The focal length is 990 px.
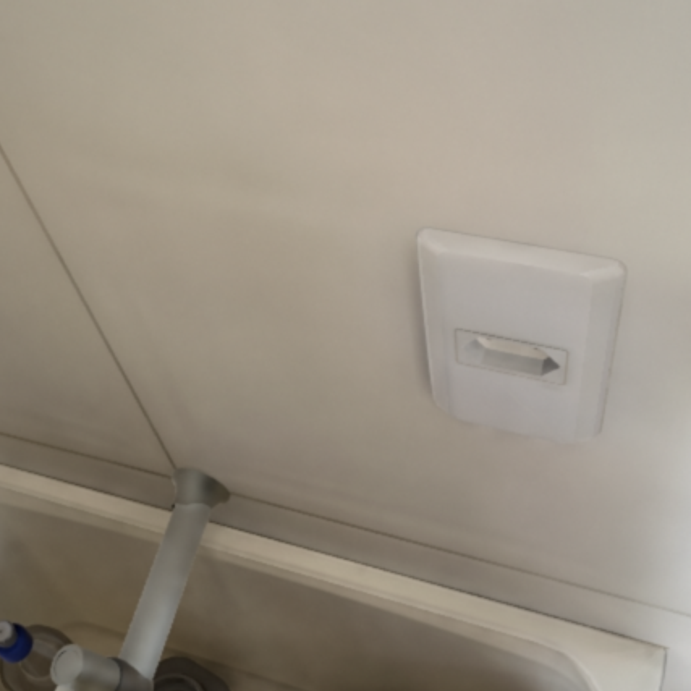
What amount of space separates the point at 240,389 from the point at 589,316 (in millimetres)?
206

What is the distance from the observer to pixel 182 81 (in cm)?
32.5

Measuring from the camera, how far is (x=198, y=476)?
23.66 inches

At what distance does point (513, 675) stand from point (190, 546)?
9.21 inches

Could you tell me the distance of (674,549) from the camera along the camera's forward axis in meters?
0.48

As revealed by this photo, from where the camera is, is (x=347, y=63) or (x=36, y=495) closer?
(x=347, y=63)

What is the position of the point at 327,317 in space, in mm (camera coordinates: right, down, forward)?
(-7, -12, 413)

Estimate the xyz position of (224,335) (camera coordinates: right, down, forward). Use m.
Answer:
(-0.056, -0.004, 0.454)

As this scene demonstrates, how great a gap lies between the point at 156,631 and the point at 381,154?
348mm

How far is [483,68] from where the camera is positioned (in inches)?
11.02

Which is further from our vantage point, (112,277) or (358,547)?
(358,547)

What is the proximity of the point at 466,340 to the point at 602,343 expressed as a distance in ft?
0.17

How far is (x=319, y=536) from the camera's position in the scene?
24.50 inches

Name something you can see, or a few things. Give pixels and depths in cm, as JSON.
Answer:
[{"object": "tap lever", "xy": [70, 669], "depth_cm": 50.5}, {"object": "wall tap", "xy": [195, 513], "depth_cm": 59.7}, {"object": "white wall socket", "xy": [513, 305], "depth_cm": 35.0}]

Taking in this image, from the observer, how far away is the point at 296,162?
0.34 metres

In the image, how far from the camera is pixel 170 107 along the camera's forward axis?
337 millimetres

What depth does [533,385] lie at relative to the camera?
0.39 m

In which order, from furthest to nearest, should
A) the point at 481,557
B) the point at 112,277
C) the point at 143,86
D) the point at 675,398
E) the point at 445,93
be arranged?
1. the point at 481,557
2. the point at 112,277
3. the point at 675,398
4. the point at 143,86
5. the point at 445,93
